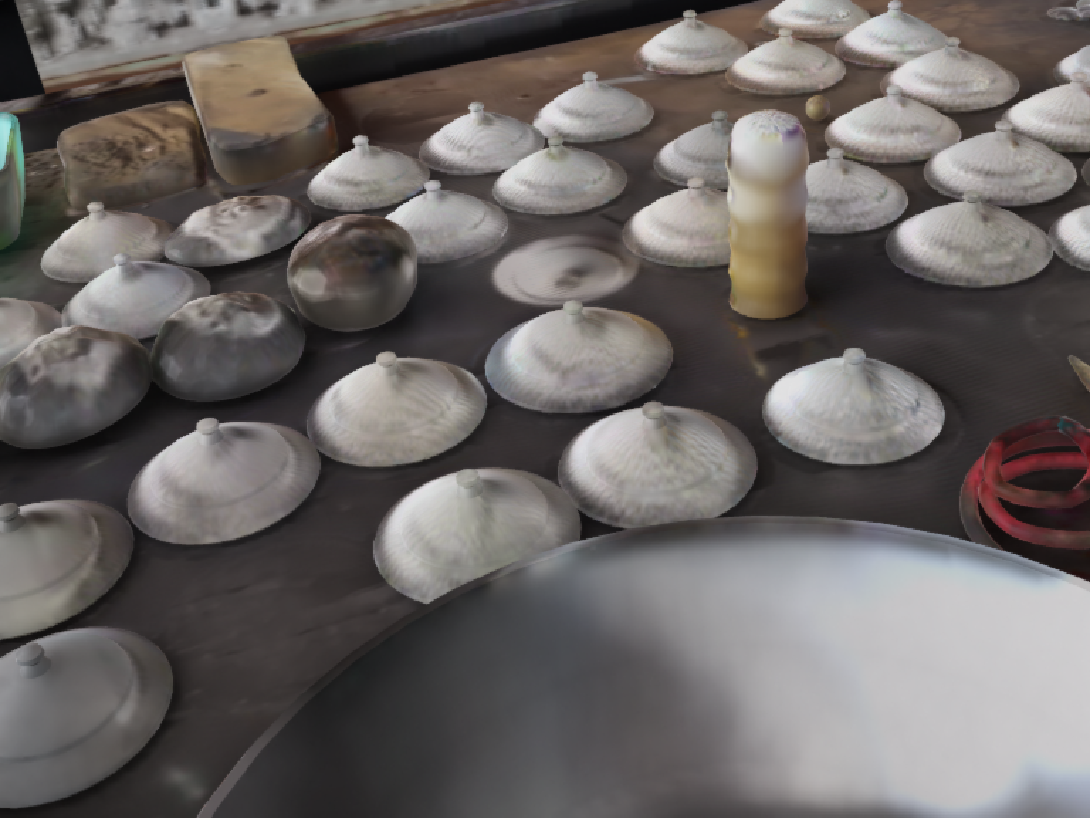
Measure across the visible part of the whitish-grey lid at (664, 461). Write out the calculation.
Actual size: about 3.0 cm
Edge pixels: (558, 476), (754, 450)
Apparent size = sqrt((754 - 558)^2 + (476 - 450)^2) = 198 px
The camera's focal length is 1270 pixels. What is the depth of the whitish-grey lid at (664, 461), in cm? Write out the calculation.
Depth = focal length * actual size / apparent size = 1270 * 3.0 / 198 = 19.2 cm
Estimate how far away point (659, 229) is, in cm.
25.2
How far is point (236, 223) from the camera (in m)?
0.268
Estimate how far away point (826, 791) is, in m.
0.142
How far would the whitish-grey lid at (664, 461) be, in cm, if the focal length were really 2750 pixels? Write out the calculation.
Depth = focal length * actual size / apparent size = 2750 * 3.0 / 198 = 41.7 cm
